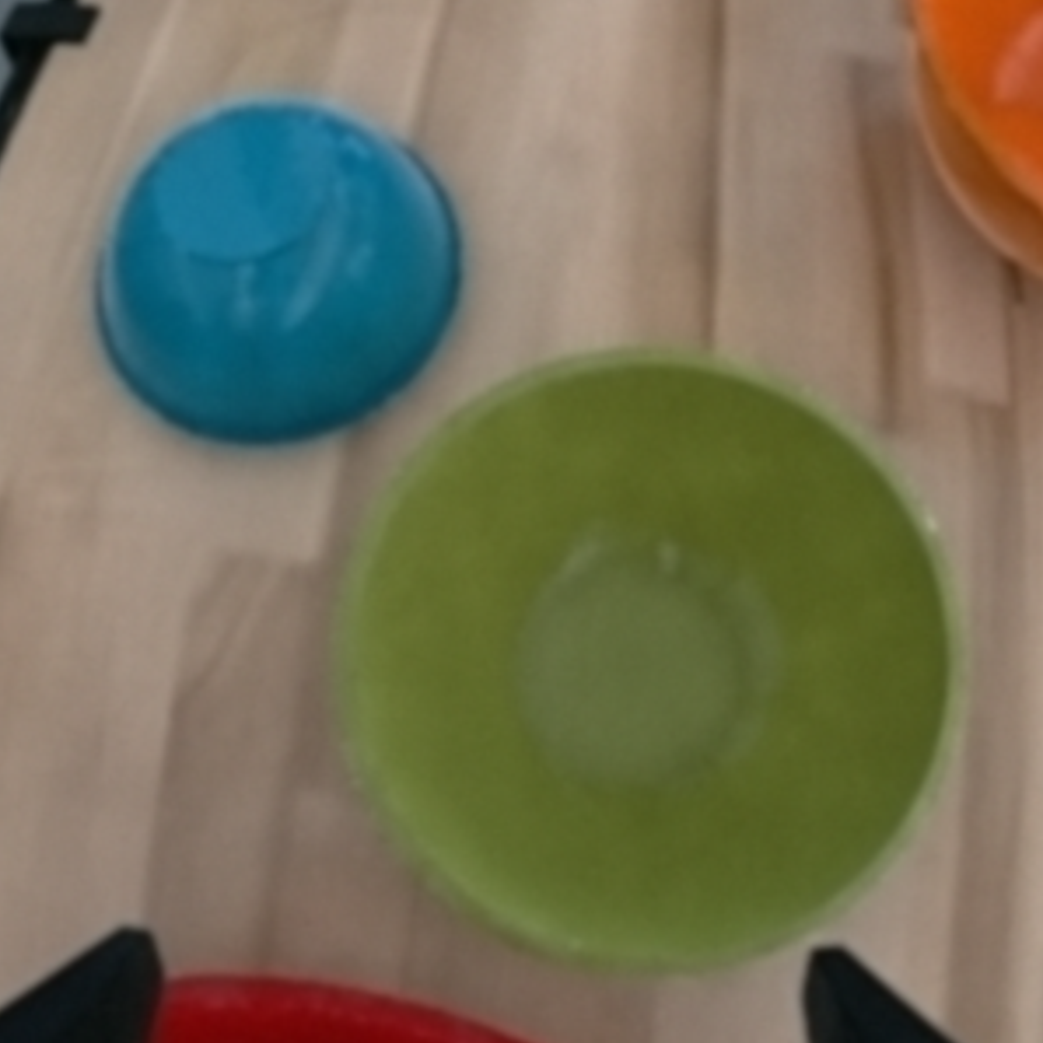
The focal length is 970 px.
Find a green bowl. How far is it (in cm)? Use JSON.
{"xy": [582, 670], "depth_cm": 33.3}
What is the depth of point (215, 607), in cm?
33.5
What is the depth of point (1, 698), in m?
0.31
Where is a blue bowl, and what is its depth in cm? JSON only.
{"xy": [299, 250], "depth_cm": 32.3}
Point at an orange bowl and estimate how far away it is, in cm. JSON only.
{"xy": [1016, 26], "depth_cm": 43.6}
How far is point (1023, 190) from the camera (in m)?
0.31
